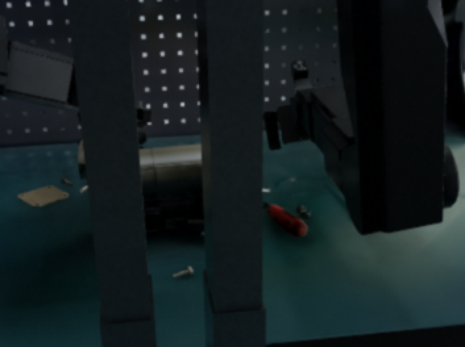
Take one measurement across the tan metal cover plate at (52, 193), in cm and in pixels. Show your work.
Real size ≈ 7.1 cm
Edges: (23, 202), (62, 190)
Size in pixels = sqrt((62 - 23)^2 + (202 - 190)^2) = 41 px
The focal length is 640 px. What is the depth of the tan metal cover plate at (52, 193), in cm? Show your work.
Distance from the camera = focal length * real size / size in pixels = 640 * 7.1 / 41 = 110.8 cm
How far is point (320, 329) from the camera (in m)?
0.74
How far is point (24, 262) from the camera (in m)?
0.90
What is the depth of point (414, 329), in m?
0.74
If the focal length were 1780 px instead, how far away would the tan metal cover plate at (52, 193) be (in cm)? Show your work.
Distance from the camera = focal length * real size / size in pixels = 1780 * 7.1 / 41 = 308.2 cm
